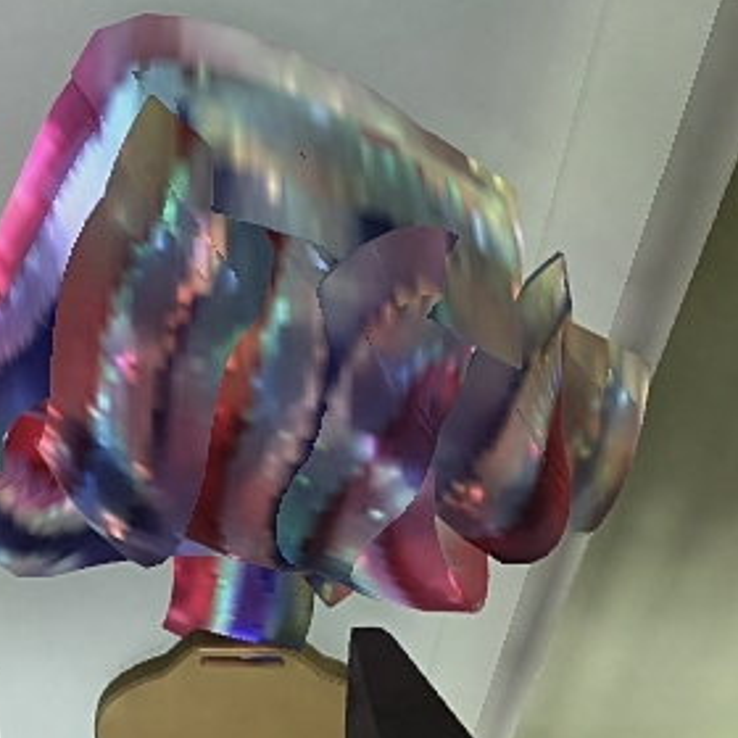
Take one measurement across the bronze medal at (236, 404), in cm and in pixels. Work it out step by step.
Physical size: about 4.1 cm
Opposite edges: (13, 191), (454, 611)
Apparent size = sqrt((454 - 13)^2 + (611 - 191)^2) = 609 px
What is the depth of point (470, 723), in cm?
11.7
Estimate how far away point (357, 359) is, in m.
0.062
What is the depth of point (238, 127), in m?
0.065
